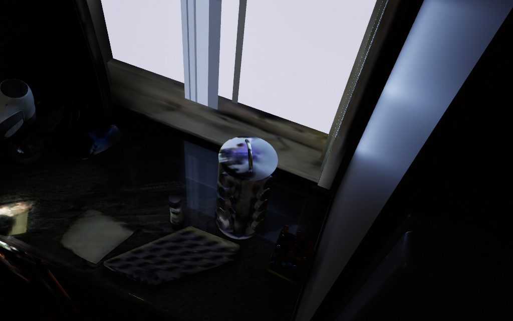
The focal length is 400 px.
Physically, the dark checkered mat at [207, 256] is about 1.2 feet in length.
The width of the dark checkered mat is 0.5 feet.
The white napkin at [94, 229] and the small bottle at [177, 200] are 1.0 feet apart.
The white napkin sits 4.4 feet from the camera.
